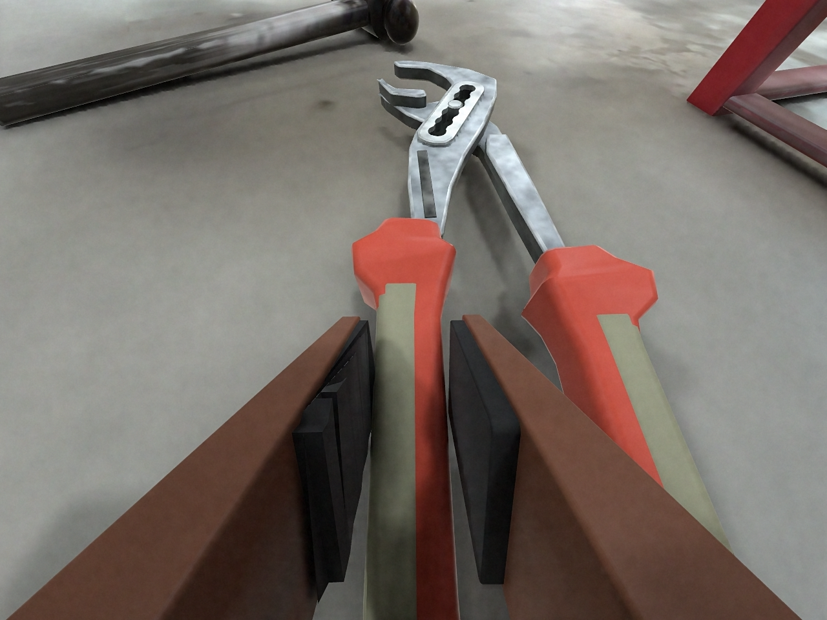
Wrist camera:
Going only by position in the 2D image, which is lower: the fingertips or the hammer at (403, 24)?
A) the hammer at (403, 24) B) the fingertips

B

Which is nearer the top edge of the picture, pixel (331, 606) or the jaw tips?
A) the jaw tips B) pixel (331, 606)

A

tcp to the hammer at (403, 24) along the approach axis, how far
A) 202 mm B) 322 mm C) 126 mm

A

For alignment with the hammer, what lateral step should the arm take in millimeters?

Left 9 mm.

